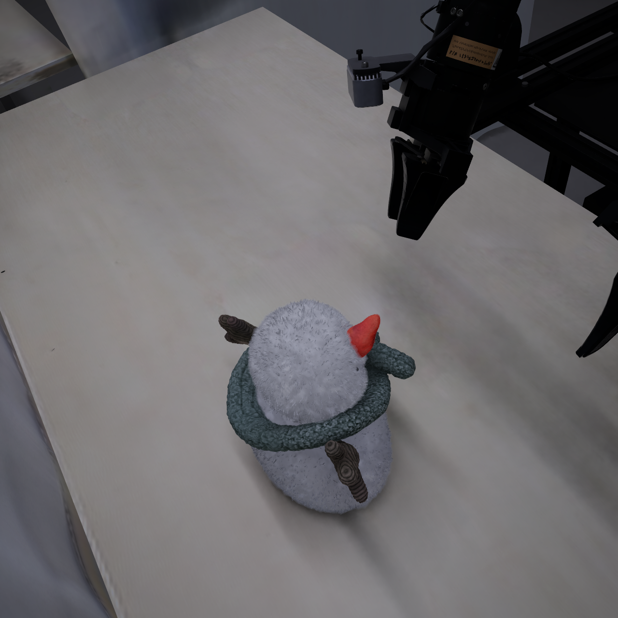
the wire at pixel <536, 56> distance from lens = 93.4 centimetres
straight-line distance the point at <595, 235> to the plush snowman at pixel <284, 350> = 49.9 centimetres
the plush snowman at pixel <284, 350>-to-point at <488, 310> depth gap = 24.6 centimetres
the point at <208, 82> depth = 112.9 centimetres
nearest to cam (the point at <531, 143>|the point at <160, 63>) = The point at <160, 63>
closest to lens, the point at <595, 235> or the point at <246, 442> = The point at <246, 442>
